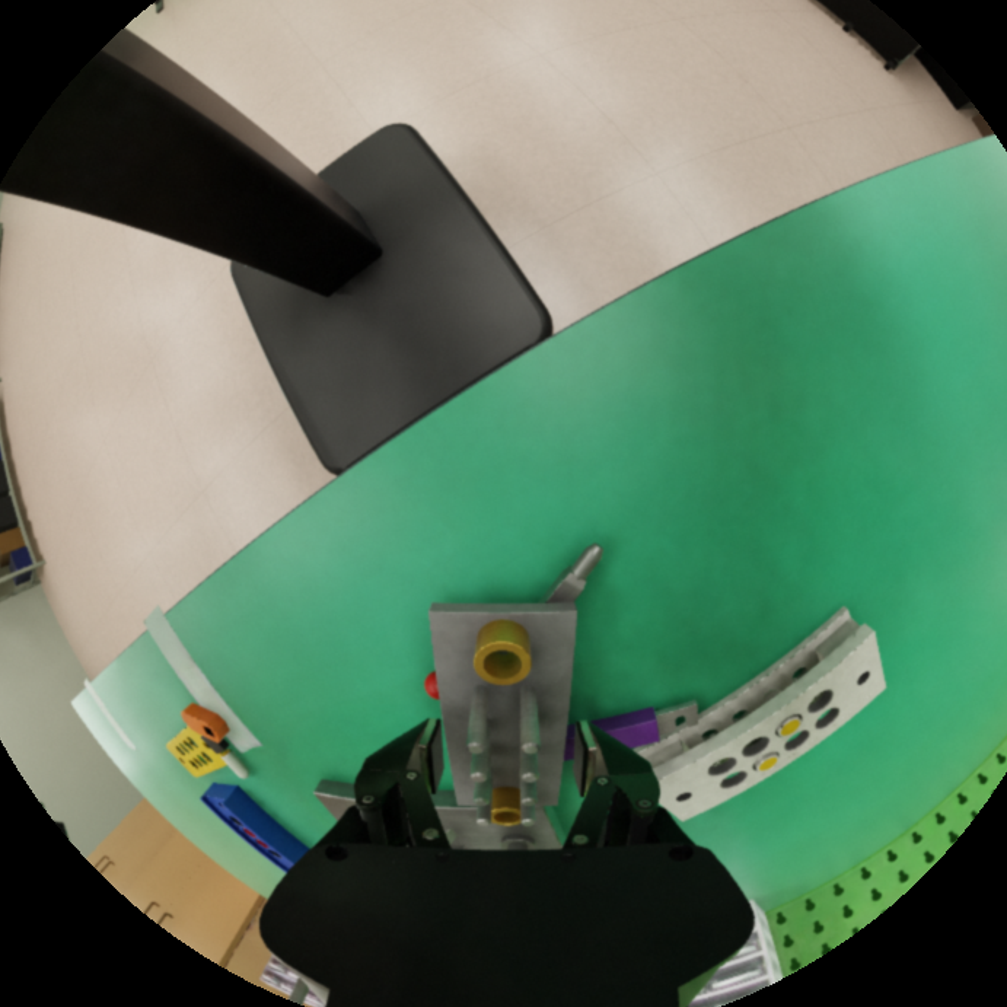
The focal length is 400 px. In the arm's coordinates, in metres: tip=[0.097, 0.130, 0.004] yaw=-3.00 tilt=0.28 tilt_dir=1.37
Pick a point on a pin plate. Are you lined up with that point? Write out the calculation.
Pin plate: pixel (507, 660)
Going straight down, the gripper lands at: (513, 704)
Error right in the picture ≈ -0.003 m
Error up in the picture ≈ 0.031 m
Picture right, in the arm's axes = (cos(yaw), sin(yaw)) = (cos(-3.00), sin(-3.00)) = (-0.990, -0.141)
Picture up, in the arm's axes = (-sin(yaw), cos(yaw)) = (0.141, -0.990)
Move = error right · picture right + error up · picture up = -0.003 · (-0.990, -0.141) + 0.031 · (0.141, -0.990) = (0.007, -0.030) m
Target = tip + move = (0.097, 0.130) + (0.007, -0.030) = (0.104, 0.100) m
Length of the move = √(0.007² + (-0.030)²) = 0.031 m
Lined up (within 0.02 m)? 0.031 ≥ 0.02, so no
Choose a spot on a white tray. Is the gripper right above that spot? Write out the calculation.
White tray: pixel (685, 767)
Going straight down, the gripper lands at: (513, 704)
Error right in the picture ≈ 0.090 m
Error up in the picture ≈ -0.045 m
Picture right, in the arm's axes = (cos(yaw), sin(yaw)) = (cos(-3.00), sin(-3.00)) = (-0.990, -0.141)
Picture up, in the arm's axes = (-sin(yaw), cos(yaw)) = (0.141, -0.990)
Move = error right · picture right + error up · picture up = 0.090 · (-0.990, -0.141) + (-0.045) · (0.141, -0.990) = (-0.095, 0.032) m
Target = tip + move = (0.097, 0.130) + (-0.095, 0.032) = (0.002, 0.162) m
Length of the move = √((-0.095)² + 0.032²) = 0.100 m
Lined up (within 0.02 m)? 0.100 ≥ 0.02, so no
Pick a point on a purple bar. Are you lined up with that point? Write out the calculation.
Purple bar: pixel (653, 726)
Going straight down, the gripper lands at: (513, 704)
Error right in the picture ≈ 0.072 m
Error up in the picture ≈ -0.028 m
Picture right, in the arm's axes = (cos(yaw), sin(yaw)) = (cos(-3.00), sin(-3.00)) = (-0.990, -0.141)
Picture up, in the arm's axes = (-sin(yaw), cos(yaw)) = (0.141, -0.990)
Move = error right · picture right + error up · picture up = 0.072 · (-0.990, -0.141) + (-0.028) · (0.141, -0.990) = (-0.075, 0.018) m
Target = tip + move = (0.097, 0.130) + (-0.075, 0.018) = (0.022, 0.148) m
Length of the move = √((-0.075)² + 0.018²) = 0.077 m
Lined up (within 0.02 m)? 0.077 ≥ 0.02, so no
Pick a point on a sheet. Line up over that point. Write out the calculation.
Sheet: pixel (219, 746)
Going straight down, the gripper lands at: (513, 704)
Error right in the picture ≈ -0.263 m
Error up in the picture ≈ -0.148 m
Picture right, in the arm's axes = (cos(yaw), sin(yaw)) = (cos(-3.00), sin(-3.00)) = (-0.990, -0.141)
Picture up, in the arm's axes = (-sin(yaw), cos(yaw)) = (0.141, -0.990)
Move = error right · picture right + error up · picture up = -0.263 · (-0.990, -0.141) + (-0.148) · (0.141, -0.990) = (0.240, 0.184) m
Target = tip + move = (0.097, 0.130) + (0.240, 0.184) = (0.337, 0.314) m
Length of the move = √(0.240² + 0.184²) = 0.302 m
Lined up before moving (within 0.02 m)? 0.302 ≥ 0.02, so no
